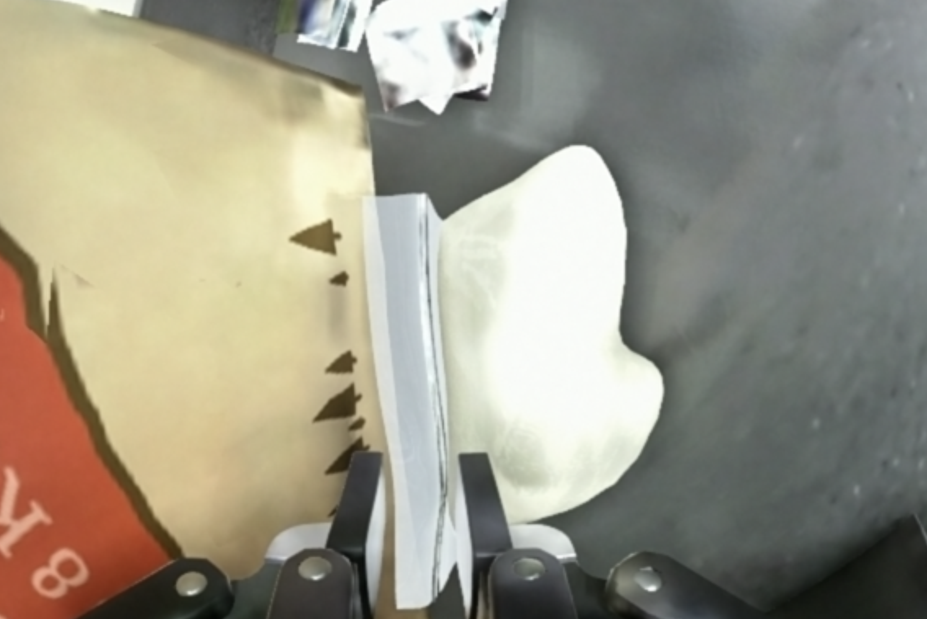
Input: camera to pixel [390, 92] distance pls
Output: 17.8 cm.
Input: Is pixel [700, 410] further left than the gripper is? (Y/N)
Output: N.
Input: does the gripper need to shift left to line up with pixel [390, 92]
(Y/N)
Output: Y.
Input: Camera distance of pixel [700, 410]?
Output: 14.4 cm.
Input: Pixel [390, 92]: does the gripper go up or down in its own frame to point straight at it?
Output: Up.
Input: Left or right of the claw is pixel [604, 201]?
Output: Right.
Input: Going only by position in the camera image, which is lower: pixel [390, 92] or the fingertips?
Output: The fingertips.
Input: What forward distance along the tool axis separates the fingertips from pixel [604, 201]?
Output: 5.0 cm.
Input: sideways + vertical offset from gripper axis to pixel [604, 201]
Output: Right: 6.2 cm, then up: 7.3 cm.
